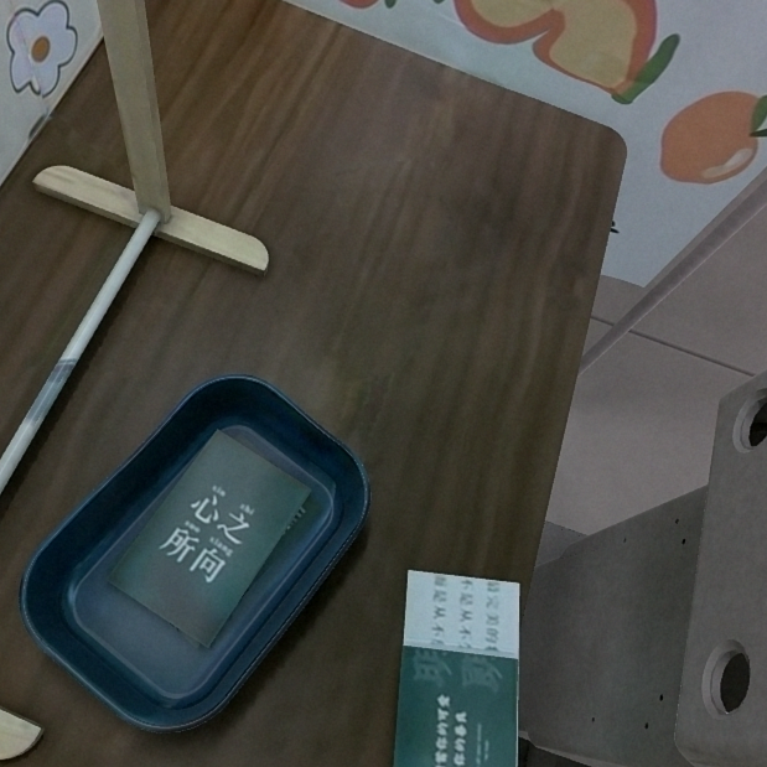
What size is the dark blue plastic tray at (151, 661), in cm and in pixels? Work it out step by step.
True size: about 24.6 cm
Edges: (82, 686), (307, 414)
Apparent size = sqrt((307 - 82)^2 + (686 - 414)^2) = 353 px
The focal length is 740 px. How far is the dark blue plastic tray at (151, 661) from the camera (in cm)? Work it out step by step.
Distance from the camera = focal length * true size / apparent size = 740 * 24.6 / 353 = 51.6 cm
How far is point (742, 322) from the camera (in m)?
1.650
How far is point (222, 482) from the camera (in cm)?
60.3
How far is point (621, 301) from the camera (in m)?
1.625
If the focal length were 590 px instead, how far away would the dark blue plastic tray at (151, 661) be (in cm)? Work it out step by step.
Distance from the camera = focal length * true size / apparent size = 590 * 24.6 / 353 = 41.1 cm
